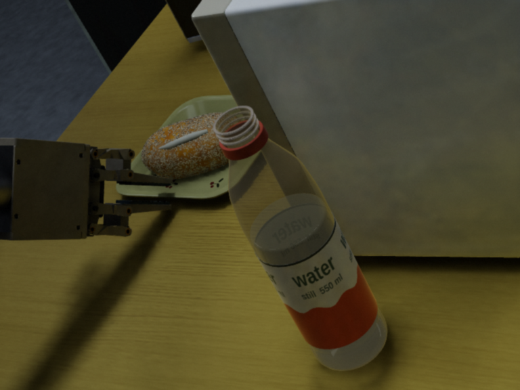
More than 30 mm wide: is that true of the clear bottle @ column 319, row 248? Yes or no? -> Yes.
